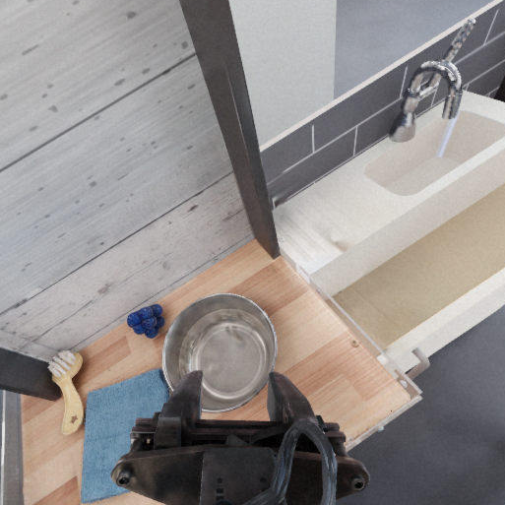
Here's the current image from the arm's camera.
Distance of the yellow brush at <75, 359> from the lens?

362mm

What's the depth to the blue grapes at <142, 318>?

338mm

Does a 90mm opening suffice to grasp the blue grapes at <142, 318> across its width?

Yes

